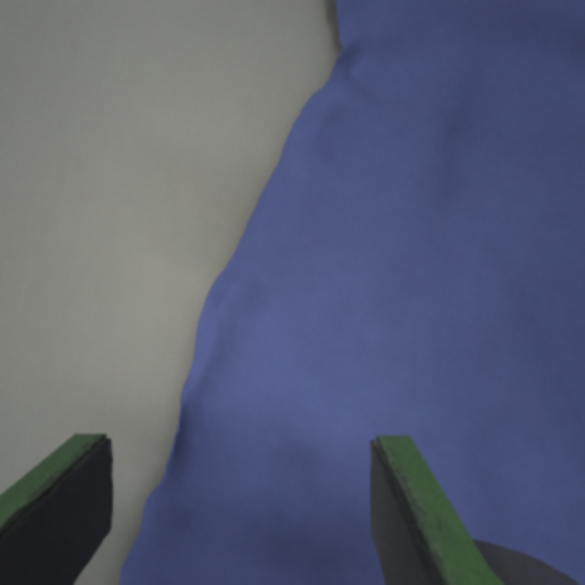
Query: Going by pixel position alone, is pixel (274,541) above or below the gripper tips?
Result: below
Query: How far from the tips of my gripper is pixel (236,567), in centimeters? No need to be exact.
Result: 11 centimeters
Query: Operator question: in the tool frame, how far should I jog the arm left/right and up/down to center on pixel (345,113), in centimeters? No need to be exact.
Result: right: 4 centimeters, then up: 12 centimeters
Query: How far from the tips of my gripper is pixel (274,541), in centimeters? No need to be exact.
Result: 10 centimeters
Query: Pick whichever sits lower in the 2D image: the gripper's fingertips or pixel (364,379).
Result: the gripper's fingertips
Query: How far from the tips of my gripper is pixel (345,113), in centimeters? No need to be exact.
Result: 16 centimeters
